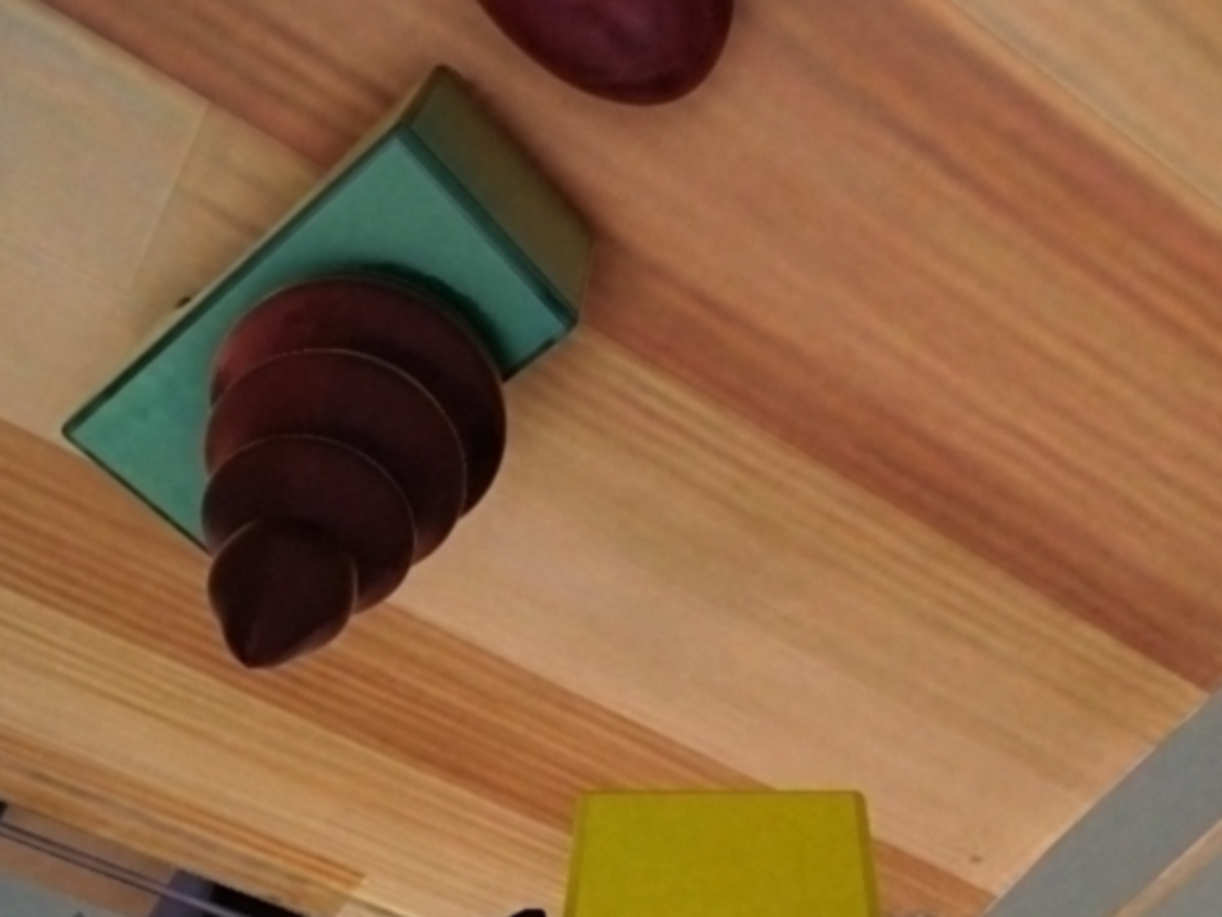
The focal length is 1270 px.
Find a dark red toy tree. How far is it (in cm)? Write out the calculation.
Position in the image: (383, 403)
Edge pixels: (210, 557), (461, 315)
Span in the image = √((461 − 210)² + (557 − 315)²) = 349 px
Physical span ≈ 3.8 cm
Distance from the camera = focal length × physical span ÷ span in the image = 1270 × 3.8 ÷ 349 = 13.8 cm
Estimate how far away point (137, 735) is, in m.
0.22
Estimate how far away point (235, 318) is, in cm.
14.7
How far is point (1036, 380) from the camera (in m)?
0.18
